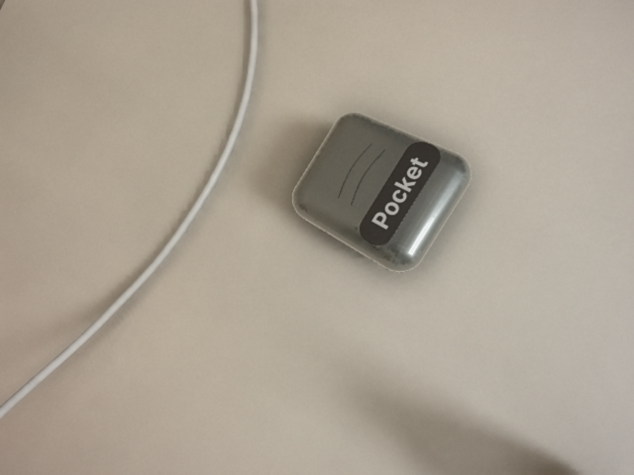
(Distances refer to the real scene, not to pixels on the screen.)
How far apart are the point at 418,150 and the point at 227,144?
0.081 m

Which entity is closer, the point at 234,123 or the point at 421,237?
the point at 421,237

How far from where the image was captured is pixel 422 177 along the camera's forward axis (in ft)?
0.244

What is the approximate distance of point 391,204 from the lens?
75 mm

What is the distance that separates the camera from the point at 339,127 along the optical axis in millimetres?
84

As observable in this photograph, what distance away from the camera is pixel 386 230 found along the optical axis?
7.5 centimetres

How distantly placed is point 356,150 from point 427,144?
0.067 ft

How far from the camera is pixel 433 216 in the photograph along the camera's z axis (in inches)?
2.88

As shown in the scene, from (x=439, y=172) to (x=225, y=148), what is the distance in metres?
0.088

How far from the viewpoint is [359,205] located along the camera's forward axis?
78 mm

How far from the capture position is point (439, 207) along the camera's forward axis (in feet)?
0.240

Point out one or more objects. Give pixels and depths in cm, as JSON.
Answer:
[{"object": "white cable", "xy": [240, 115], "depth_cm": 11.7}, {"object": "grey case", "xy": [378, 217], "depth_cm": 7.6}]

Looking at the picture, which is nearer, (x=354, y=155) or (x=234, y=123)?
(x=354, y=155)

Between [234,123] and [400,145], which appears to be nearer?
[400,145]

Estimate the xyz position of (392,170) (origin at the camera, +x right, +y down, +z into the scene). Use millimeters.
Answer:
(22, -20, 77)

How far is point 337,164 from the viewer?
8.2 centimetres

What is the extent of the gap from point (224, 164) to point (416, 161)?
0.267 ft

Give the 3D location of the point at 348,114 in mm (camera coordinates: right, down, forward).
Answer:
(10, -40, 85)
